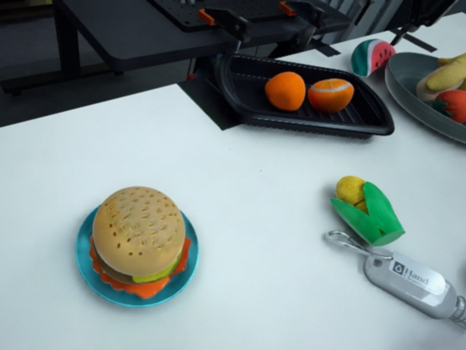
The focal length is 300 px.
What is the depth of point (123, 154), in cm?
32.2
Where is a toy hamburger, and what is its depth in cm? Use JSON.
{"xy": [149, 245], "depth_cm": 19.3}
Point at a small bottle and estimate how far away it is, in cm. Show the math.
Position in the image: (391, 275)
Edges: (381, 289), (401, 253)
Apparent size = sqrt((401 - 381)**2 + (289 - 253)**2) = 41 px
Actual size ~ 3.9 cm
Distance from the camera = focal length * actual size / apparent size = 300 * 3.9 / 41 = 28.5 cm
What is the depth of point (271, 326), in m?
0.237
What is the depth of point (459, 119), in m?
0.458
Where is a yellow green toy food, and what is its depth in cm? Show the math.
Position in the image: (353, 198)
Edges: (351, 227), (384, 194)
Apparent size = sqrt((384 - 351)**2 + (227 - 194)**2) = 47 px
Actual size ~ 4.5 cm
Distance from the camera = focal length * actual size / apparent size = 300 * 4.5 / 47 = 28.7 cm
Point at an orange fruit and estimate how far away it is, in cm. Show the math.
Position in the image: (281, 92)
Edges: (265, 91), (304, 91)
Apparent size = 304 - 265 = 39 px
Actual size ~ 5.1 cm
Distance from the camera = focal length * actual size / apparent size = 300 * 5.1 / 39 = 39.2 cm
